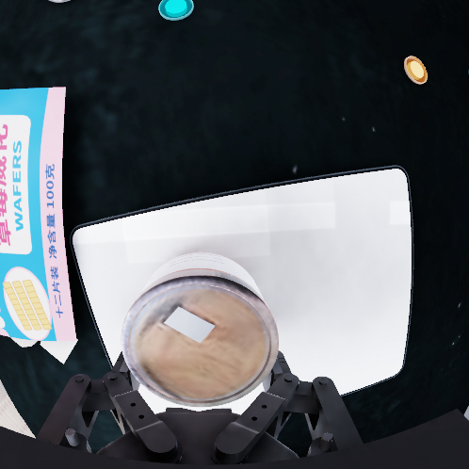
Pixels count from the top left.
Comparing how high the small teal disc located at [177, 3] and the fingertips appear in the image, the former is higher.
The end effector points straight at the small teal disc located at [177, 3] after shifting 2.2 cm to the left and 27.4 cm up.
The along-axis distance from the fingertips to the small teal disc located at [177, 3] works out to 4.3 cm.
